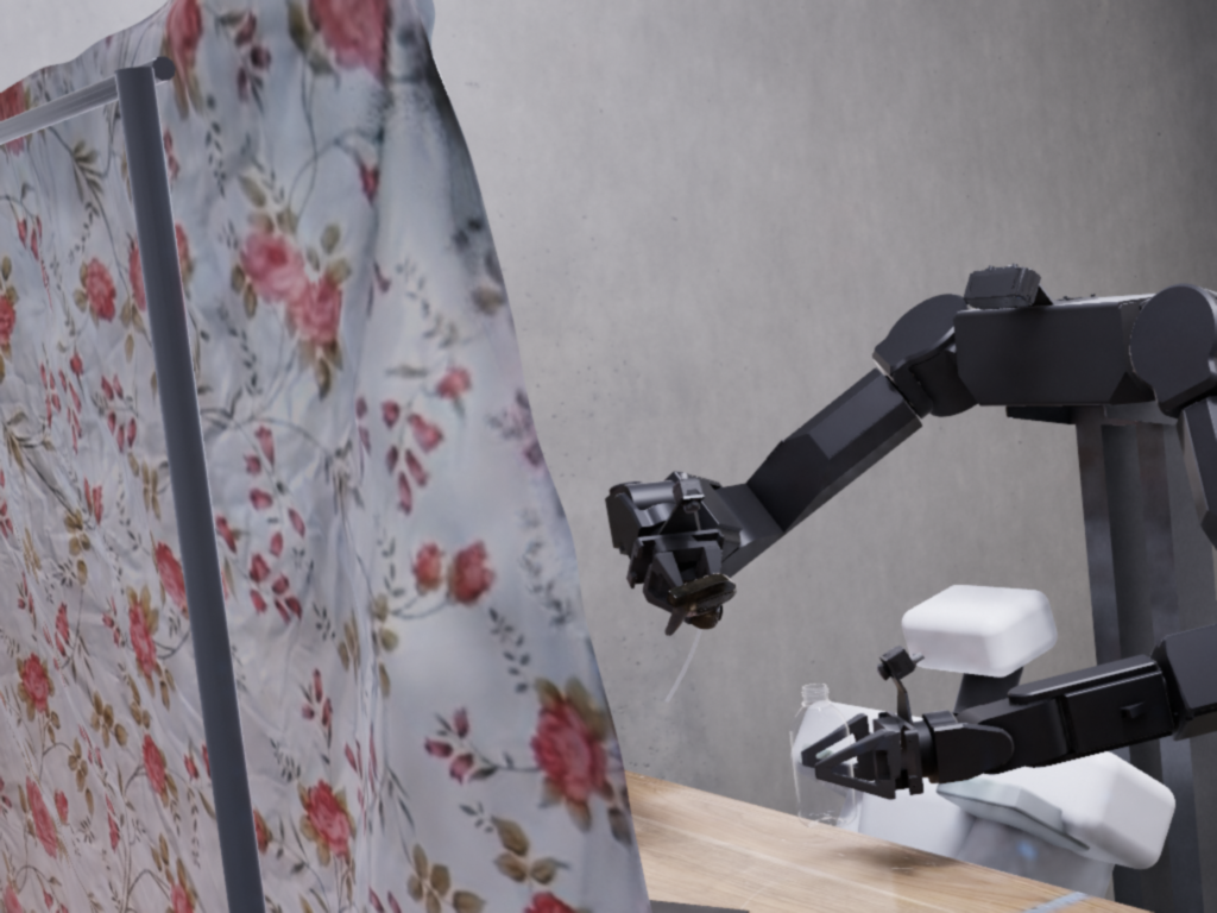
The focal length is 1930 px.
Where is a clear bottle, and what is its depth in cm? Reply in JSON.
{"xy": [828, 737], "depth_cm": 190.5}
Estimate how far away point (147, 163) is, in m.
1.218
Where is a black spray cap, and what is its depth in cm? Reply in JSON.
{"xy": [700, 605], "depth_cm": 203.2}
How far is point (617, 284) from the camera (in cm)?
304.7
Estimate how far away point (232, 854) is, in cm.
126.1
